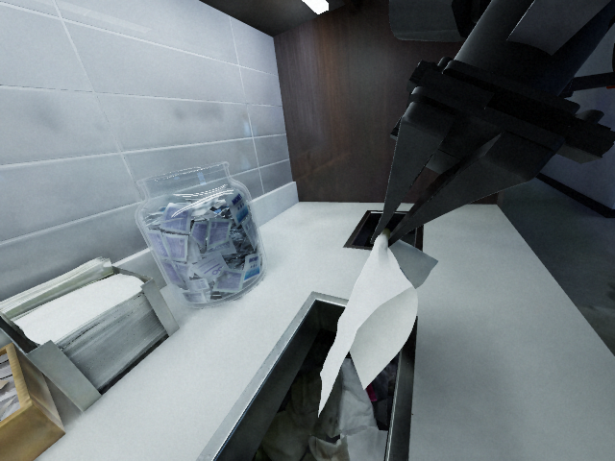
[INFO] camera range to the white paper towel at 381,284: 15.2 cm.
[INFO] camera range to the metal napkin holder at 75,379: 26.3 cm.
[INFO] camera range to the napkins at 94,266: 37.8 cm.
